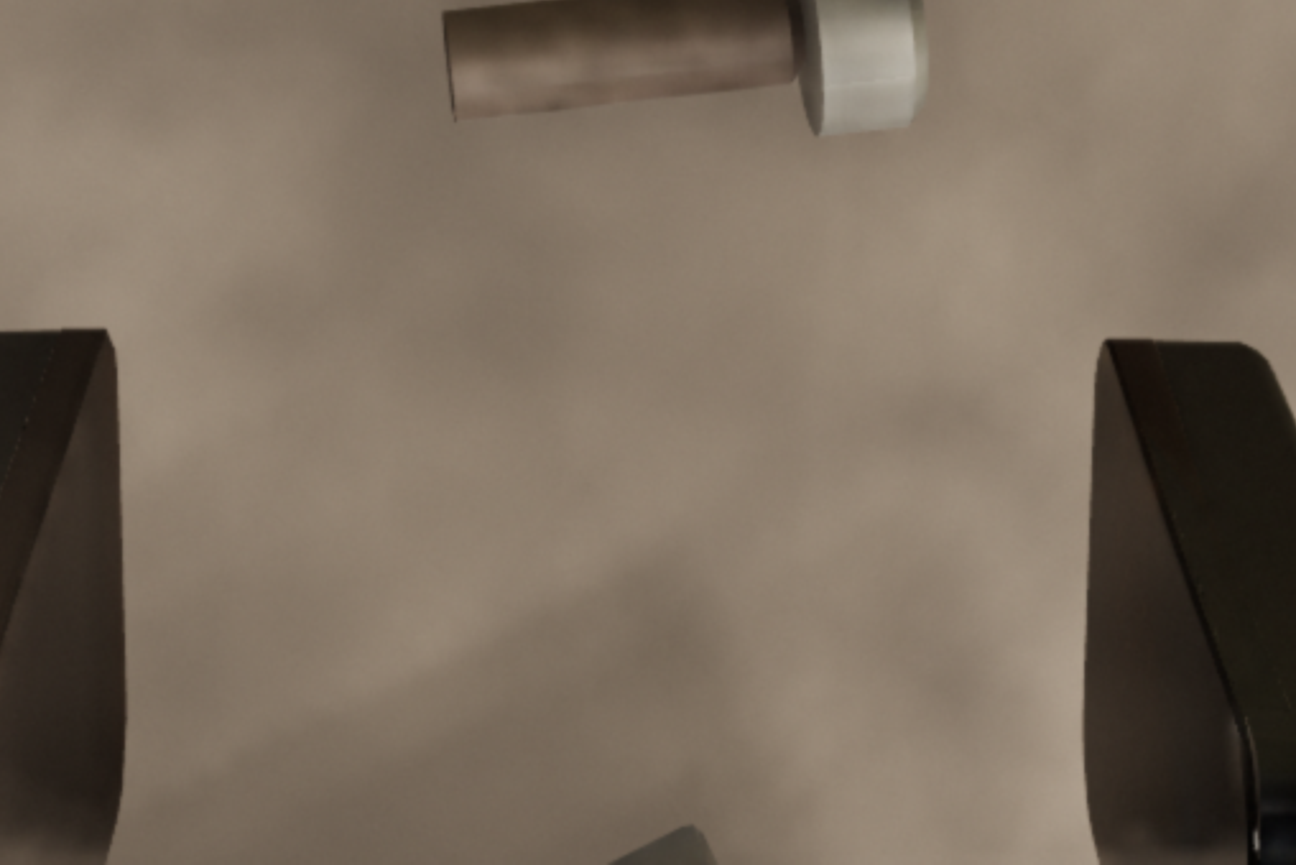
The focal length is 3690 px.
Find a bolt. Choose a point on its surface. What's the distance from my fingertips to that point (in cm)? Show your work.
Where the fingertips would meet: pixel (605, 536), depth ~ 15.6 cm
Bolt: pixel (817, 31), depth ~ 20.2 cm
Ahead = object depth - fingertip depth = 20.2 - 15.6 = 4.6 cm
Right of the fingertips ~ 1.2 cm
Down from the fingertips ~ -2.0 cm
Straight-line distance = sqrt(ahead**2 + right**2 + down**2) = sqrt(4.6**2 + 1.2**2 + (-2.0)**2) = 5.2 cm
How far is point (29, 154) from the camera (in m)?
0.21
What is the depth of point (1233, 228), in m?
0.22
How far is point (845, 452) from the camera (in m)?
0.22
